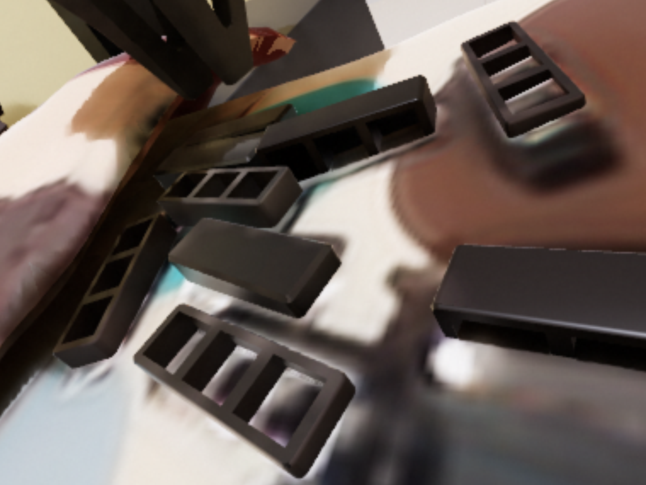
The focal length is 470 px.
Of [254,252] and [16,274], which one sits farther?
[16,274]

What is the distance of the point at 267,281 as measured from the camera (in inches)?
3.33

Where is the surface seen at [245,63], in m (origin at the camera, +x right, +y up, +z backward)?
(-0.024, 0.056, -0.145)

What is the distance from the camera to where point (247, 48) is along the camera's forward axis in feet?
0.478

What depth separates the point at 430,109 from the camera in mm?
104

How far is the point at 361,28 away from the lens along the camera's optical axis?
2.628ft

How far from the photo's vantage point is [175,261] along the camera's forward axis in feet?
0.347

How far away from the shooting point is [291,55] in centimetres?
66.1

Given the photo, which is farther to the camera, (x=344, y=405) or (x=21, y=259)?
(x=21, y=259)

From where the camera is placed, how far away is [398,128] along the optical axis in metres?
0.113

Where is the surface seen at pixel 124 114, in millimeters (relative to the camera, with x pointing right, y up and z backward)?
(-68, 44, -160)

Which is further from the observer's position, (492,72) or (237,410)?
(492,72)

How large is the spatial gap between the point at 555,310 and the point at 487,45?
8.7cm

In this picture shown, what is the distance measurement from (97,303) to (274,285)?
0.056 meters

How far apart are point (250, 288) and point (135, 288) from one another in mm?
43

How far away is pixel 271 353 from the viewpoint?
0.073m

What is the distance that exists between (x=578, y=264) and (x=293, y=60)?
0.668 m

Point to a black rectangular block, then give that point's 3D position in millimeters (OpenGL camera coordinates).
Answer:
(169, 332), at (-30, -17, -91)
